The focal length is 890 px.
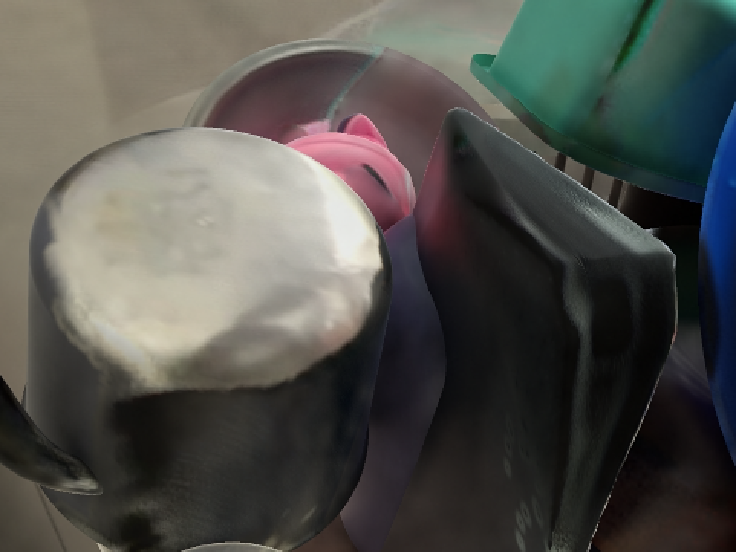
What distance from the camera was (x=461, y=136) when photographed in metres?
0.296

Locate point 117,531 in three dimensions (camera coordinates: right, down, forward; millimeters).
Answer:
(-80, 82, 279)

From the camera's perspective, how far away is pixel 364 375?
26.9cm

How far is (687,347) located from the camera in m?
0.293

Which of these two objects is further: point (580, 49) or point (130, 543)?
point (580, 49)

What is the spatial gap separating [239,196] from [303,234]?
0.025 m

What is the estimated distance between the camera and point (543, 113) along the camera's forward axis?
320 millimetres

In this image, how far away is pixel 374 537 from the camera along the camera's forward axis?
15.10 inches

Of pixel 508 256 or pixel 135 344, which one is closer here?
pixel 135 344

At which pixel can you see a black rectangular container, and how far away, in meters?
(501, 523), 0.266 meters

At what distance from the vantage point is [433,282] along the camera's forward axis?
305 millimetres

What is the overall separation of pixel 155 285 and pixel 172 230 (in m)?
0.023

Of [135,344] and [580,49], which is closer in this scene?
[135,344]

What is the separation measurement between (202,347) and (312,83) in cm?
23.8

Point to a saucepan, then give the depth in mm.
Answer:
(240, 323), 239 mm

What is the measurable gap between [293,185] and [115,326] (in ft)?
0.267

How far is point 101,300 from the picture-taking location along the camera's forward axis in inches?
9.21

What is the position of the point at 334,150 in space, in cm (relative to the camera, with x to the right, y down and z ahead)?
(-1.3, -5.0, 35.5)

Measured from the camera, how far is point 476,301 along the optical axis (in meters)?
0.273
